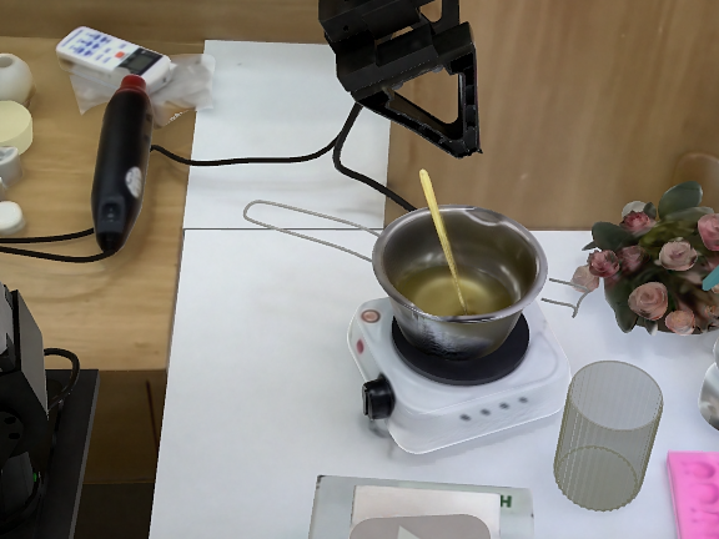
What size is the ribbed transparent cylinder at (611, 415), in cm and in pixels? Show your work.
Real size ≈ 10.3 cm
Edges: (593, 510), (622, 361)
Apparent size = √((622 - 593)² + (510 - 361)²) = 152 px
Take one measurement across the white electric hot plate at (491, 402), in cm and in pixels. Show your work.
Real size ≈ 14.5 cm
Edges: (364, 383), (557, 340)
Apparent size = √((557 - 364)² + (383 - 340)²) = 198 px
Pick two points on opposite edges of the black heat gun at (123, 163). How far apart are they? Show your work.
Real size ≈ 4.1 cm
Edges: (96, 159), (147, 167)
Apparent size = √((147 - 96)² + (167 - 159)²) = 52 px
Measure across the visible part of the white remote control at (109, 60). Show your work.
Real size ≈ 10.8 cm
Edges: (58, 42), (164, 81)
Apparent size = √((164 - 58)² + (81 - 42)²) = 113 px
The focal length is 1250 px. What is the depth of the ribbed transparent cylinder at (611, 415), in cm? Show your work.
Depth = focal length × real size / apparent size = 1250 × 10.3 / 152 = 84.7 cm
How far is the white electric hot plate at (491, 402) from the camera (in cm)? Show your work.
Depth = focal length × real size / apparent size = 1250 × 14.5 / 198 = 91.5 cm
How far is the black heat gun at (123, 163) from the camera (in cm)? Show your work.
Depth = focal length × real size / apparent size = 1250 × 4.1 / 52 = 98.6 cm
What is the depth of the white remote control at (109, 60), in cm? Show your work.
Depth = focal length × real size / apparent size = 1250 × 10.8 / 113 = 119.5 cm
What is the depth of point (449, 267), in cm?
88.4
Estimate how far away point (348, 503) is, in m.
0.761
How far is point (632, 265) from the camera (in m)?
0.973
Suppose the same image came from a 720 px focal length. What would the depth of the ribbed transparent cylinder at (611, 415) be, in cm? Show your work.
Depth = focal length × real size / apparent size = 720 × 10.3 / 152 = 48.8 cm
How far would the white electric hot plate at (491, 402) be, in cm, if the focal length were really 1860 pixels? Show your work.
Depth = focal length × real size / apparent size = 1860 × 14.5 / 198 = 136.2 cm
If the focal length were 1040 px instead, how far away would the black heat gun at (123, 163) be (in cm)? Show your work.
Depth = focal length × real size / apparent size = 1040 × 4.1 / 52 = 82.0 cm
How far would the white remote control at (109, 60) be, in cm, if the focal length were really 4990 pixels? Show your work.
Depth = focal length × real size / apparent size = 4990 × 10.8 / 113 = 476.9 cm
